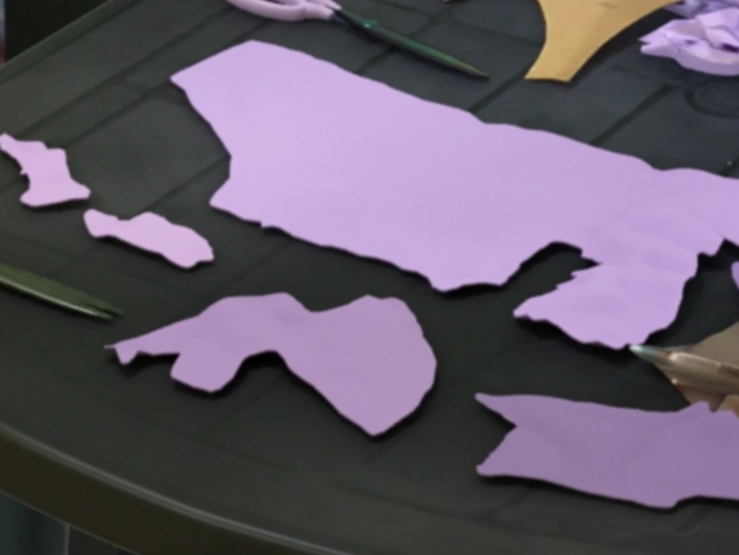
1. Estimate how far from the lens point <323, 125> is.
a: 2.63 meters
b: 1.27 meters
a
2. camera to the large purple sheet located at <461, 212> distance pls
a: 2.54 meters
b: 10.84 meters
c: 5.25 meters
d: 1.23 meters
a
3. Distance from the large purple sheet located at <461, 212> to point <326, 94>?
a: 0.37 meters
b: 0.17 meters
b
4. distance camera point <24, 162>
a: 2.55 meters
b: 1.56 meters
a
